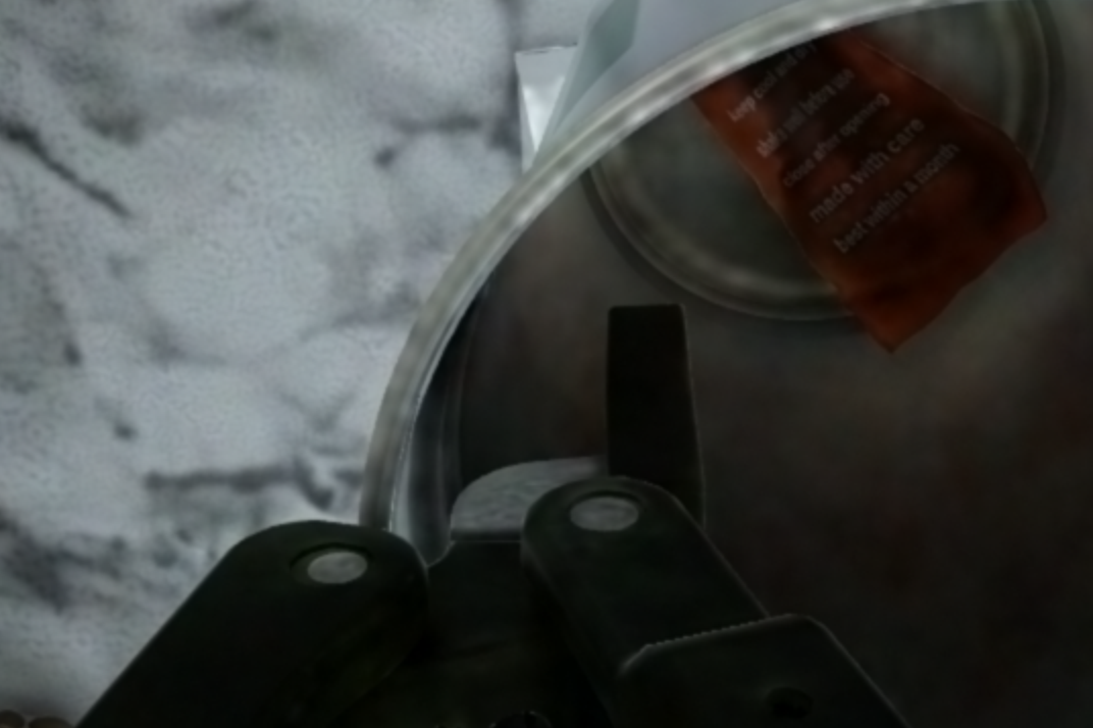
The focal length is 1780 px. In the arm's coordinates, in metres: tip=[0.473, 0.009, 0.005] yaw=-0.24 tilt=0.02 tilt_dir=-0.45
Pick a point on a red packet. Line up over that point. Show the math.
Red packet: pixel (843, 117)
Going straight down, the gripper lands at: (815, 159)
Offset right in the picture ~ 0.004 m
Offset up in the picture ~ 0.006 m
Picture right, in the arm's axes = (cos(yaw), sin(yaw)) = (cos(-0.24), sin(-0.24)) = (0.971, -0.238)
Picture up, in the arm's axes = (-sin(yaw), cos(yaw)) = (0.238, 0.971)
Move = offset right * picture right + offset up * picture up = 0.004 * (0.971, -0.238) + 0.006 * (0.238, 0.971) = (0.005, 0.005) m
New position = tip + move = (0.473, 0.009) + (0.005, 0.005) = (0.478, 0.014) m
Distance to move = sqrt(0.005**2 + 0.005**2) = 0.007 m
Already lined up (within 0.02 m)? 0.007 < 0.02, so yes
